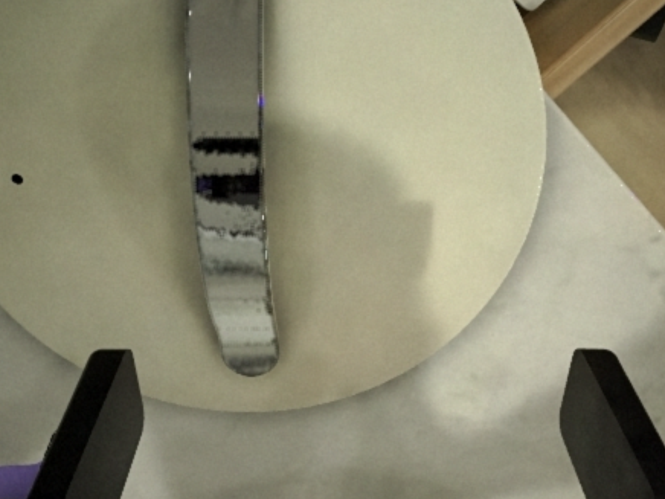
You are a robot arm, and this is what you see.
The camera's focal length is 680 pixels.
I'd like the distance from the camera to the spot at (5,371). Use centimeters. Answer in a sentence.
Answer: The depth of the spot at (5,371) is 28.8 centimeters.
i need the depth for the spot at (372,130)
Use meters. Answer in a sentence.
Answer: Relative to the camera, the spot at (372,130) sits at a depth of 0.224 meters.
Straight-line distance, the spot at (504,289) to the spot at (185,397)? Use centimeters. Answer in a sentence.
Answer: Measured in 3D, the distance from the spot at (504,289) to the spot at (185,397) is 13.8 centimeters.
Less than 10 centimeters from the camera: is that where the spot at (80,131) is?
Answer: no
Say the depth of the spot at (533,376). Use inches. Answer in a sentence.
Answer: The spot at (533,376) lies at roughly 11.8 inches from the camera.
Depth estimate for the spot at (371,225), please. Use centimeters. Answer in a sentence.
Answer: From the lens, the spot at (371,225) is about 24.2 centimeters away.
